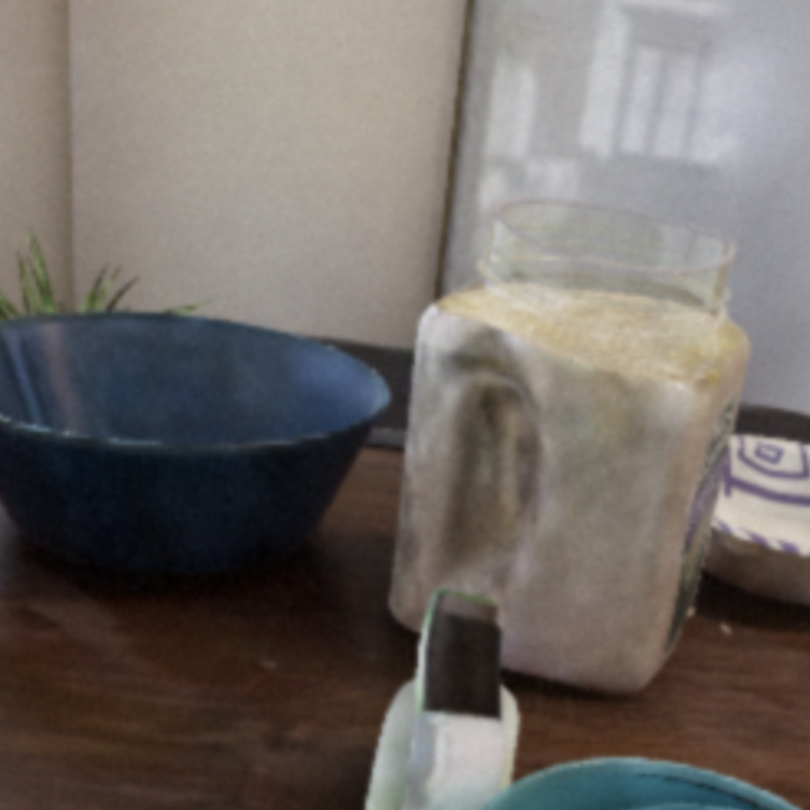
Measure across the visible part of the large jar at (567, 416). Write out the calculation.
True size: about 17.9 cm
Opposite edges: (512, 671), (613, 207)
Size in the image = sqrt((613 - 512)^2 + (671 - 207)^2) = 475 px
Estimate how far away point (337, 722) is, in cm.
39.2
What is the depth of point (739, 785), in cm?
29.6
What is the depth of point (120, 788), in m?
0.346
